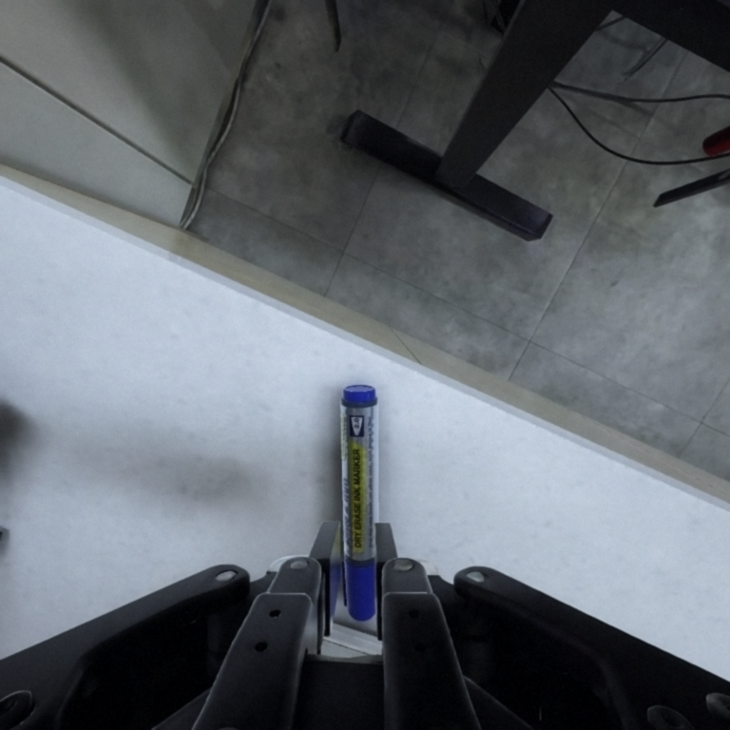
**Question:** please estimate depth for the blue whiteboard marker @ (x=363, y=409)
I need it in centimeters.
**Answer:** 17.0

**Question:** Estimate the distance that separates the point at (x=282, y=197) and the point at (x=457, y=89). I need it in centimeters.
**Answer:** 52.9

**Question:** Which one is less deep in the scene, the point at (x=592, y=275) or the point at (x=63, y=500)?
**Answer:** point at (x=63, y=500)

